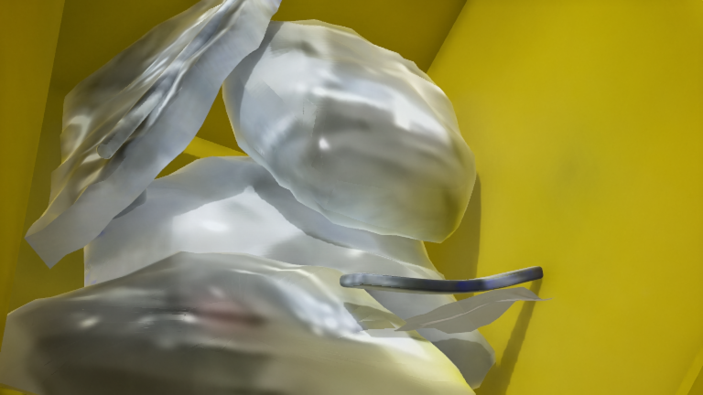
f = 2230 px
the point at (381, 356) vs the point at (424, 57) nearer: The point at (381, 356).
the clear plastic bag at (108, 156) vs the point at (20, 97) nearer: The point at (20, 97).
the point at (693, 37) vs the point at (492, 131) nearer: The point at (693, 37).
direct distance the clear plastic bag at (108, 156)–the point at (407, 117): 77mm.
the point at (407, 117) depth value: 536mm.
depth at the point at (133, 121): 512mm.
